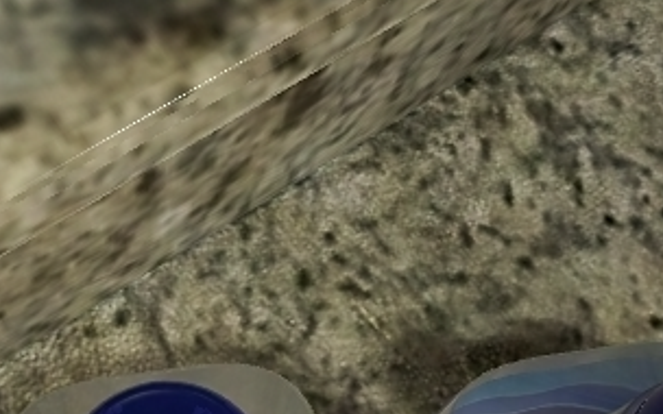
Which is farther from the spot the photo was taken from, the spot at pixel x=112, y=131 or the spot at pixel x=297, y=345? -> Farther: the spot at pixel x=297, y=345
From this vantage point, how far off is the spot at pixel x=123, y=38? -> The camera is 233 millimeters from the spot at pixel x=123, y=38.
What's the range from the camera to the spot at pixel x=190, y=51? -> Close to 234 millimeters.
Which is nearest the camera out of the spot at pixel x=295, y=301 and the spot at pixel x=75, y=42? -> Going with the spot at pixel x=75, y=42.
Taking 600 millimeters as the threshold, is the spot at pixel x=245, y=290 beyond it from the camera? True or false? -> False.
